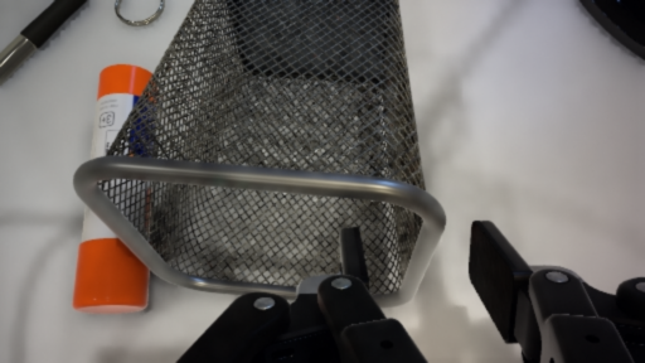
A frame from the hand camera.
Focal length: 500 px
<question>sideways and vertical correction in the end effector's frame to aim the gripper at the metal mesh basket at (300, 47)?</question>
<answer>left by 4.0 centimeters, up by 6.0 centimeters</answer>
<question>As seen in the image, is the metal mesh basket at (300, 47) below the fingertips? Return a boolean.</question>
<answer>false</answer>
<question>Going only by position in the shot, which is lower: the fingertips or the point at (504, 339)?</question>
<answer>the point at (504, 339)</answer>
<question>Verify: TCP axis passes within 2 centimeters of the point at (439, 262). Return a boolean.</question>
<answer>false</answer>
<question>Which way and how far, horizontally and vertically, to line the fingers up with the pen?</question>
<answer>left by 17.9 centimeters, up by 5.7 centimeters</answer>
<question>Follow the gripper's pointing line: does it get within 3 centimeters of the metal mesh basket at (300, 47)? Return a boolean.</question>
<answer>false</answer>
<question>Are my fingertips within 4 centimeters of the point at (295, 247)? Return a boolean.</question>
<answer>false</answer>
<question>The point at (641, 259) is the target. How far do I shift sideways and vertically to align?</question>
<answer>right by 10.2 centimeters, down by 2.2 centimeters</answer>
